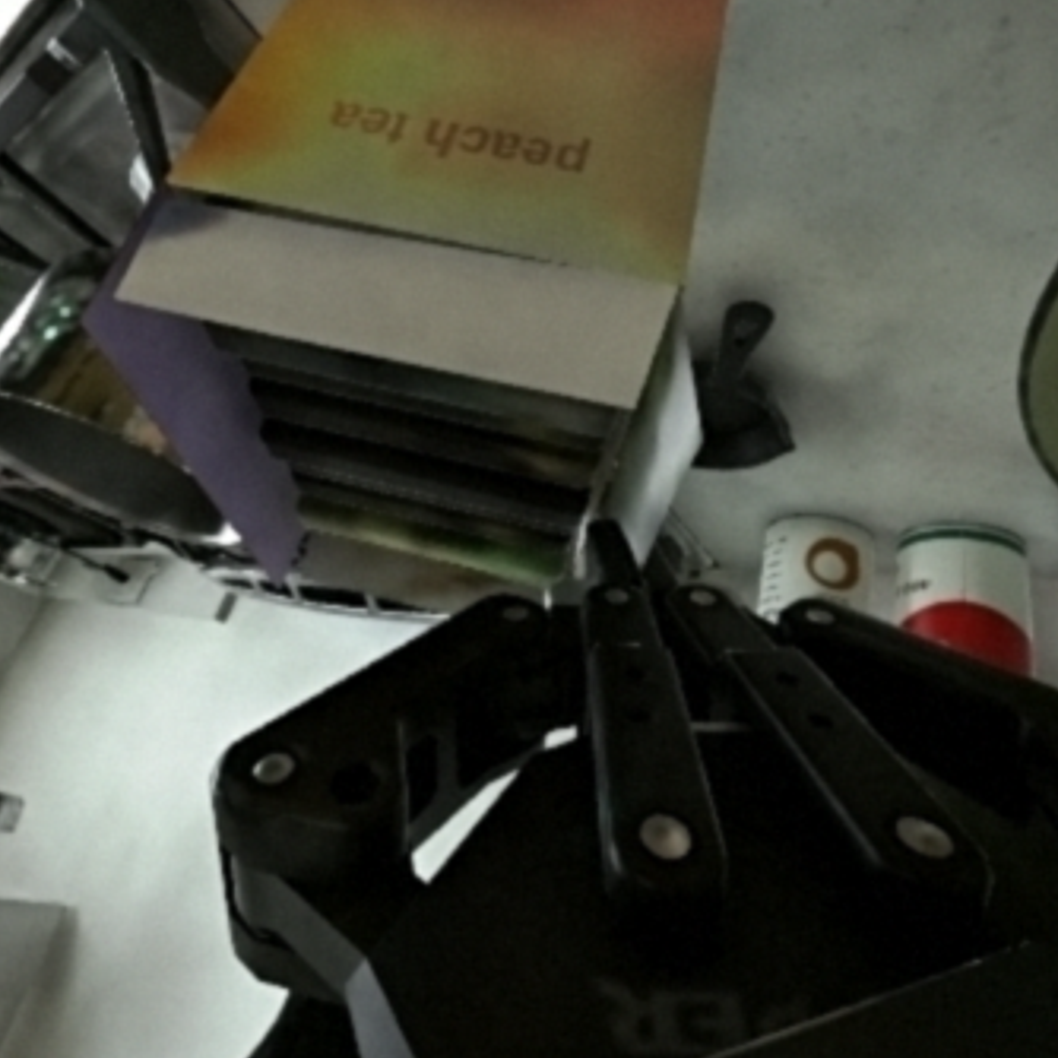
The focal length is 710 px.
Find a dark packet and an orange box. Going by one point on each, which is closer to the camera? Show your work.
Dark packet: at (457, 524), depth ≈ 19.5 cm
Orange box: at (365, 93), depth ≈ 13.2 cm
Comparison: 13.2 < 19.5
Closer to the camera: orange box
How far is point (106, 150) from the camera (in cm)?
42.4
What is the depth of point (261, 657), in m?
0.991
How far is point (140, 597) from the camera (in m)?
1.247
